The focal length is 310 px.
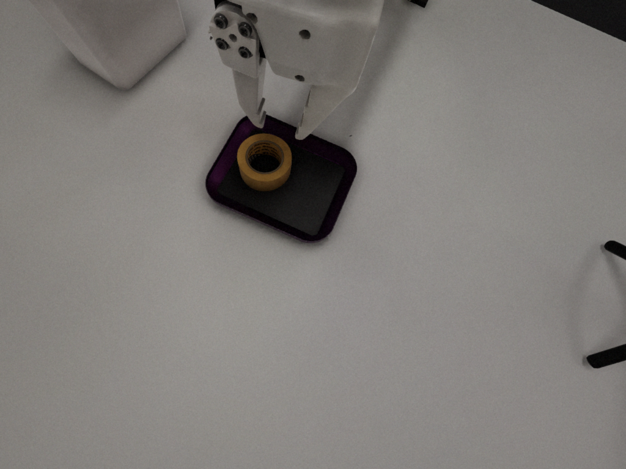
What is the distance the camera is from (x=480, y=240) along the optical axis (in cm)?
26.3

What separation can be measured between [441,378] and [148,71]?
1.147 feet

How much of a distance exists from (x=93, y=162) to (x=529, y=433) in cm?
39.0

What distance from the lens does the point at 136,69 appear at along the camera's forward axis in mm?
258

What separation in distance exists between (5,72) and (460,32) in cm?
42.6

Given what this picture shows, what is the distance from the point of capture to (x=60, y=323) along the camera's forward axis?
210 millimetres

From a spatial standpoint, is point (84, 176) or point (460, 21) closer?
point (84, 176)

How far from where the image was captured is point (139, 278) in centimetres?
22.3

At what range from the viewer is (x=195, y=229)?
0.779ft

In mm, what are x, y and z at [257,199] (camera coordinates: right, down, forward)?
(-45, -28, 246)

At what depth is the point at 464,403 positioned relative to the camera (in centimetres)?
22.5

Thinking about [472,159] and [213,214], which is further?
[472,159]

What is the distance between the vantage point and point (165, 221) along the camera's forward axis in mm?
236

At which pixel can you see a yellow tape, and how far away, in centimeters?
(280, 149), 24.0 centimeters

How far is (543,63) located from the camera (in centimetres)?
32.8

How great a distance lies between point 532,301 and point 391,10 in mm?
316

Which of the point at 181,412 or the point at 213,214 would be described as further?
the point at 213,214

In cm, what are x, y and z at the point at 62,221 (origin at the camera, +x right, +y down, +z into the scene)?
(-18.6, -0.9, 22.8)
